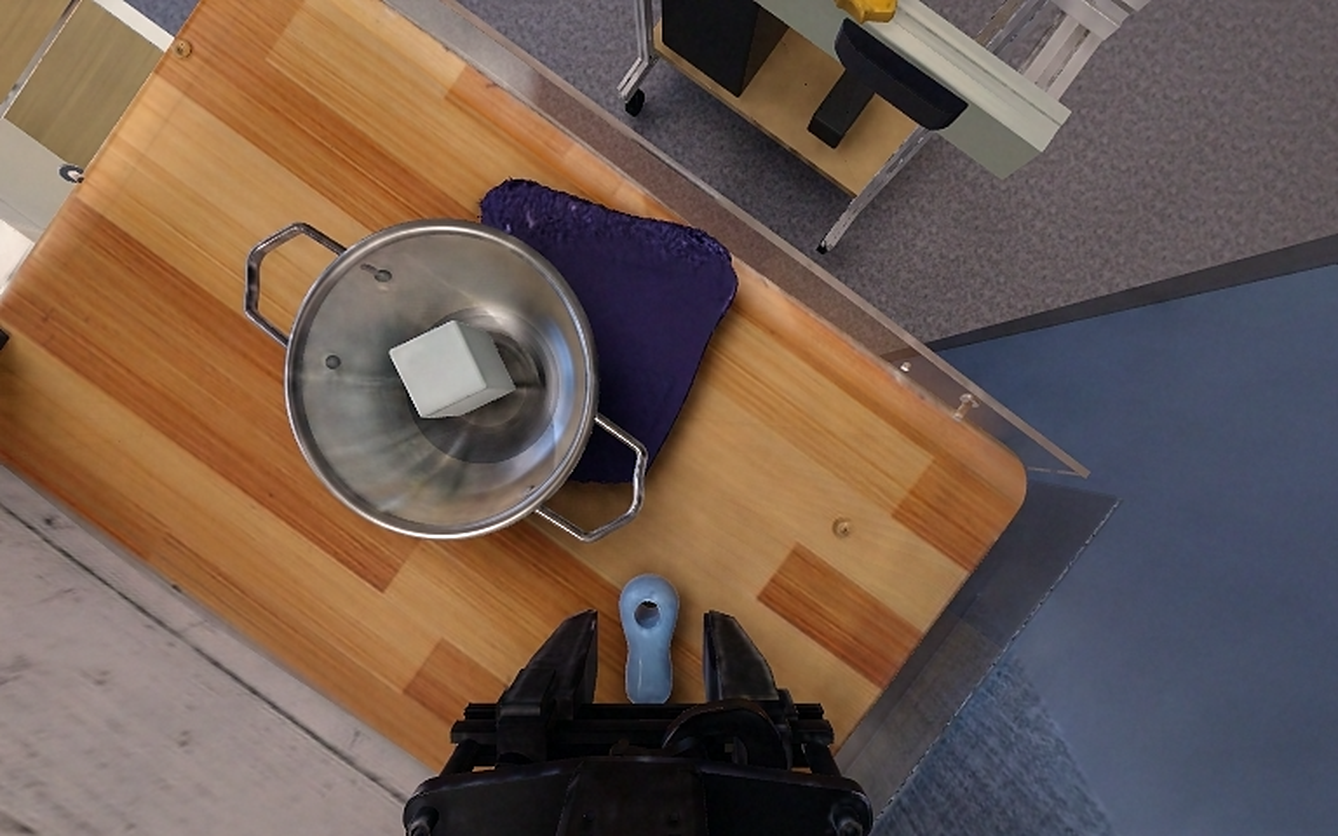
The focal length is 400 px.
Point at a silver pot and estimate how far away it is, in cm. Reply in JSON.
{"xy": [344, 443], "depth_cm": 13.1}
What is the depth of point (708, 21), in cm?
57.1
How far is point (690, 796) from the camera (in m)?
0.079
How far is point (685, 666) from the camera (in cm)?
16.5
